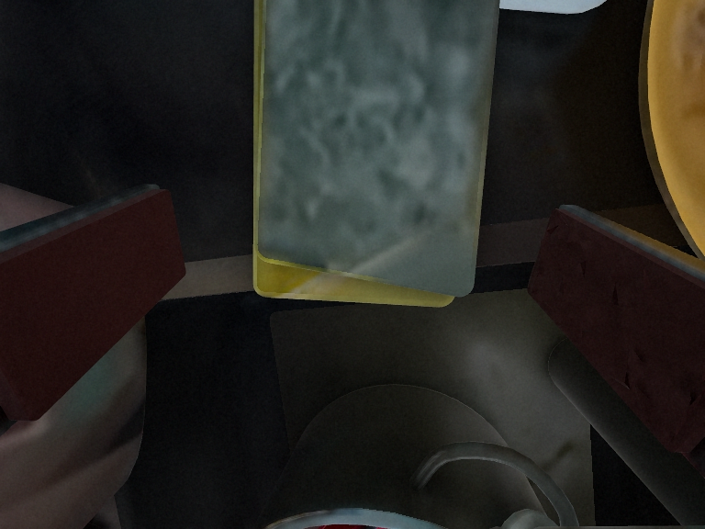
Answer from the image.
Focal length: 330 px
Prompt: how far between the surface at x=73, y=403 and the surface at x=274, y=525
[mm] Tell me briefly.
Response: 104 millimeters

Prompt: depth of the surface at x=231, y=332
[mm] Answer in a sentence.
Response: Its depth is about 287 millimeters.

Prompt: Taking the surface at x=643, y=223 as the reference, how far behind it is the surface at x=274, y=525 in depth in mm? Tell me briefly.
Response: Roughly 30 millimeters farther from the camera.

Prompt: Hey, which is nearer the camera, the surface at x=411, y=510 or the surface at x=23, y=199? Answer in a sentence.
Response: That's the surface at x=23, y=199.

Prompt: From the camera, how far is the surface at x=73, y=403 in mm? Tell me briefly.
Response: About 128 millimeters.

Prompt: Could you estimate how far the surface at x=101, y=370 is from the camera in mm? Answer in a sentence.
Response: Its depth is about 138 millimeters.

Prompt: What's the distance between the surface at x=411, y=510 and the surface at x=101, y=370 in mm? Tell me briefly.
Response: roughly 147 millimeters

